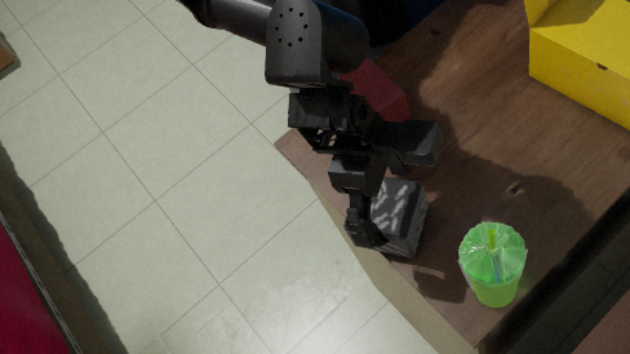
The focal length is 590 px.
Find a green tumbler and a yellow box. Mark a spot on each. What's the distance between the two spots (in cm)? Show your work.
Green tumbler: at (486, 261), depth ~ 74.0 cm
Yellow box: at (585, 51), depth ~ 93.0 cm
Offset in the image plane ~ 34.6 cm
Depth offset = 93.0 - 74.0 = 19.0 cm
Total distance = sqrt(offset in the image plane**2 + depth offset**2) = sqrt(34.6**2 + 19.0**2) = 39.5 cm
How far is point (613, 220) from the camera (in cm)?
116.5
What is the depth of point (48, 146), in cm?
221.3
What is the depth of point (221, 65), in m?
2.279
